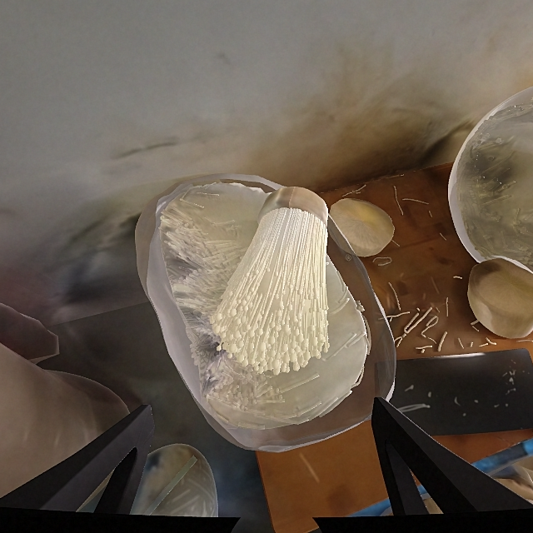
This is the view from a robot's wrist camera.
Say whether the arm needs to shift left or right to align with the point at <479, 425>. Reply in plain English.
Right, that's it.
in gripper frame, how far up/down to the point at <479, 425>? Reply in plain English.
The up/down offset of the point at <479, 425> from the tool axis, in the tool frame, is 16.1 cm down.
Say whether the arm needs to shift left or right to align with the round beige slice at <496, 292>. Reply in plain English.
Right, that's it.
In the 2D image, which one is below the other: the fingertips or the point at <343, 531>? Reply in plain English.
In the 2D image, the point at <343, 531> is below the fingertips.
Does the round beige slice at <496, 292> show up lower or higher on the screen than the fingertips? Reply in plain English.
The round beige slice at <496, 292> is higher in the picture.
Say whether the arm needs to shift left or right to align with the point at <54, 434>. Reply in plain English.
Left, that's it.
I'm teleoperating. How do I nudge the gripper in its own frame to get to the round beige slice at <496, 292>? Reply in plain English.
The TCP reaches the round beige slice at <496, 292> after a tool-frame translation of 25.1 cm to the right, 4.7 cm down and 20.9 cm forward.
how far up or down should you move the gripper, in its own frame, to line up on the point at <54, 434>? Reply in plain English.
In the gripper's own frame, the vertical correction needed to align with the point at <54, 434> is 19.6 cm down.
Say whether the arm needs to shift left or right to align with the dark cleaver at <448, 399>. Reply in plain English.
Right, that's it.
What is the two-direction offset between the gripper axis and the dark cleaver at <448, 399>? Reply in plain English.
It's 18.7 cm to the right and 14.5 cm down in the gripper's frame.
